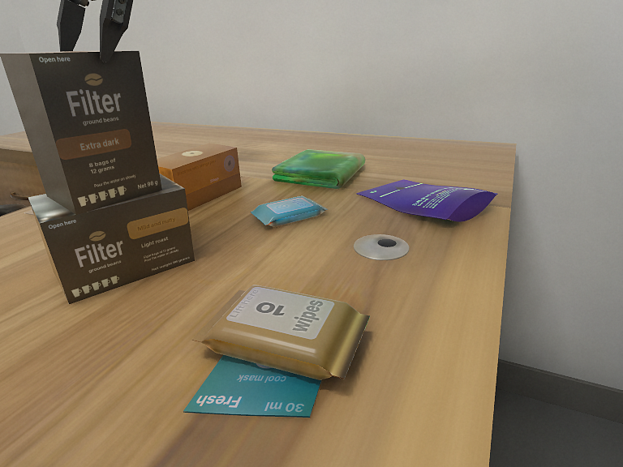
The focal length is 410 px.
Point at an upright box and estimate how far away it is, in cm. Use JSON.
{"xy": [56, 97], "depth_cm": 36.1}
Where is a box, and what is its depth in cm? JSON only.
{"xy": [145, 242], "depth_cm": 45.4}
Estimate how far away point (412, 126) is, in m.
1.093
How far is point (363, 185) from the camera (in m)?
0.743
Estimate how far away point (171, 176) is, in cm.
61.5
